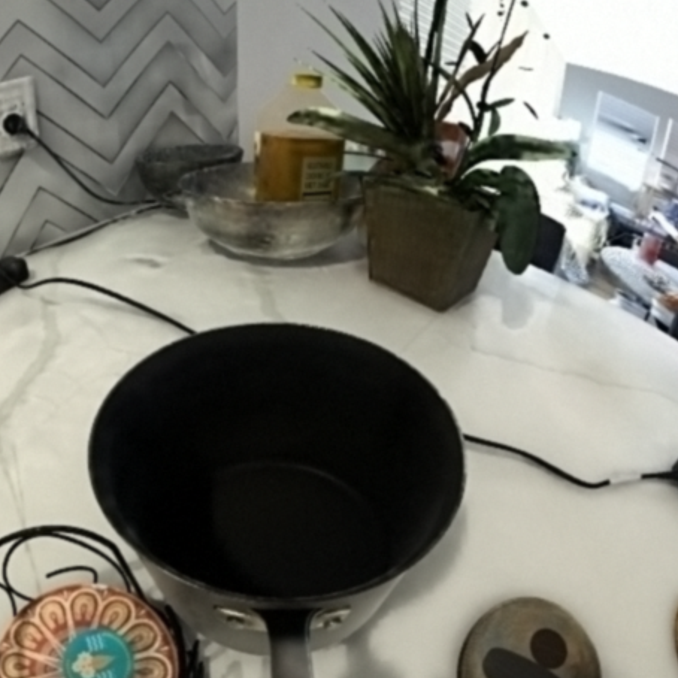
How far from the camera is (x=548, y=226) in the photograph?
2.973 feet

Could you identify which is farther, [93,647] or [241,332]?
[241,332]

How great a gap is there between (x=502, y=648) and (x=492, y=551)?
74 mm

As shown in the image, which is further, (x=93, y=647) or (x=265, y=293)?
(x=265, y=293)

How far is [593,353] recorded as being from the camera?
0.53 metres

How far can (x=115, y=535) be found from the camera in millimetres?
238

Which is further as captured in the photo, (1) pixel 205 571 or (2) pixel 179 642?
(1) pixel 205 571

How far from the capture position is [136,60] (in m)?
0.66

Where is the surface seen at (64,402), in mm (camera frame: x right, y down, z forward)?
(-241, 48, 335)

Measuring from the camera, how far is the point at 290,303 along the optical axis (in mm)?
513

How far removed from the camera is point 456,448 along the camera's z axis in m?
0.20

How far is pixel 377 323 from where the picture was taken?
1.632 ft

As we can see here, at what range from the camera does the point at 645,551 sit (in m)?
0.28

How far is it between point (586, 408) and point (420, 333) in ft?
0.66

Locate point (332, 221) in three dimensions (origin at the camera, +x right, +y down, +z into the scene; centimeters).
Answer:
(-0.5, -14.9, 55.2)

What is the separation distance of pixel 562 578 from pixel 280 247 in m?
0.47

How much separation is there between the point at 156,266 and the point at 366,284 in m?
0.29
